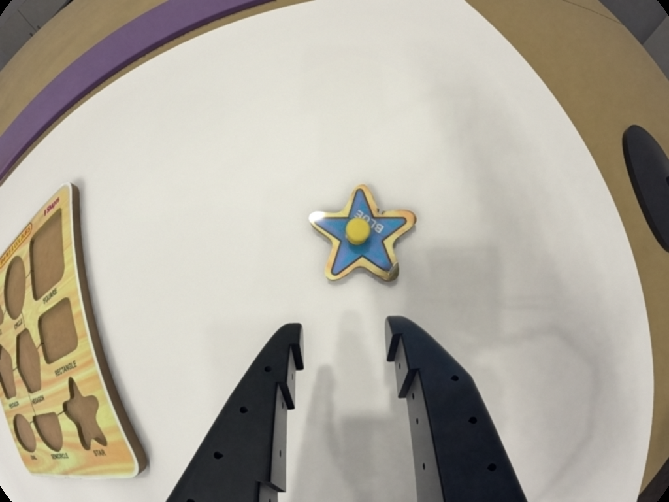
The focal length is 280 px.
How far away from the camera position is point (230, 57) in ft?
0.479

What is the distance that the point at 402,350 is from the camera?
58mm

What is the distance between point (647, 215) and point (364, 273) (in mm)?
265

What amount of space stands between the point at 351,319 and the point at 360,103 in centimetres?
10.8

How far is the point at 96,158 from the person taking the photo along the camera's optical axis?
0.134 meters

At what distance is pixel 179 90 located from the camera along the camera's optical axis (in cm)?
14.2

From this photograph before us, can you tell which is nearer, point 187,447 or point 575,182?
point 187,447

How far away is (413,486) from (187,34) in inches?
14.59

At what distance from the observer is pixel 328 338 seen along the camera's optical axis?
11.0 centimetres

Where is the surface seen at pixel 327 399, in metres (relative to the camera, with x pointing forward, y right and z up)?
(0.105, -0.003, -0.061)

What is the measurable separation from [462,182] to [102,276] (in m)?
0.195

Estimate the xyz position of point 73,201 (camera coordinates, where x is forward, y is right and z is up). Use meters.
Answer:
(0.121, -0.164, 0.031)

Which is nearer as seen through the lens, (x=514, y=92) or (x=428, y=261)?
(x=428, y=261)

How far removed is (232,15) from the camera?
7.43 inches

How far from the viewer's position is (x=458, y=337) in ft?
0.356

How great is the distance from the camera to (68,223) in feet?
0.383
